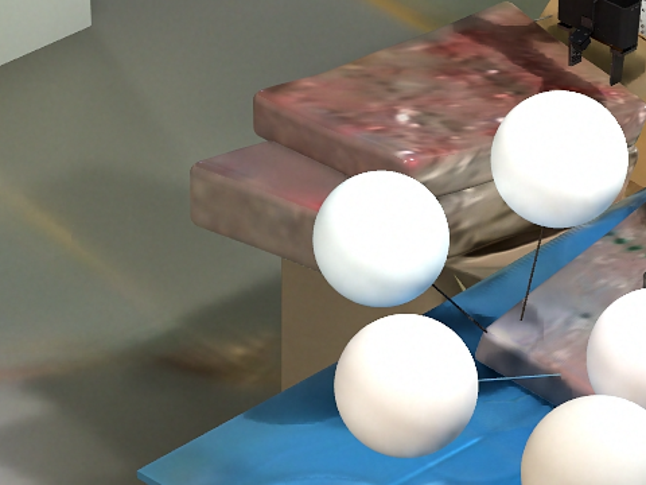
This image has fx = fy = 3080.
Operator: How much further away from here is pixel (112, 342) than pixel (318, 160), in metres?
Robot: 0.9
Operator: Is pixel (269, 352) or pixel (349, 402) the nearer one?
Robot: pixel (349, 402)
Operator: Determine whether pixel (136, 325) is positioned farther from the camera than pixel (201, 472).
Robot: yes
Operator: Straight-line distance, pixel (201, 472) to pixel (424, 434), in metres?
Robot: 0.4
Operator: the camera and pixel (424, 434) more than 3 m apart?
Robot: yes
Operator: How far does pixel (269, 352) sit from pixel (136, 325), in metres?
Robot: 0.3
